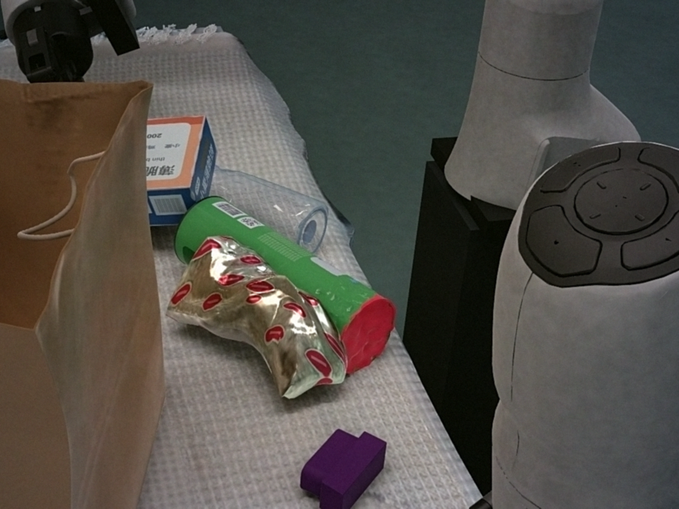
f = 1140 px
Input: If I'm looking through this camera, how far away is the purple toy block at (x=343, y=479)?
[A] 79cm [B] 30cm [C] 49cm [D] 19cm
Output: A
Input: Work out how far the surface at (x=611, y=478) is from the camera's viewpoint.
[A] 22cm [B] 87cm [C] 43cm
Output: C
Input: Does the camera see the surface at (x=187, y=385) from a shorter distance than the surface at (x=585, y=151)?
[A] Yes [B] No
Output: B
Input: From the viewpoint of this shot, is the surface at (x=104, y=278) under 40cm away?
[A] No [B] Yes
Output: A
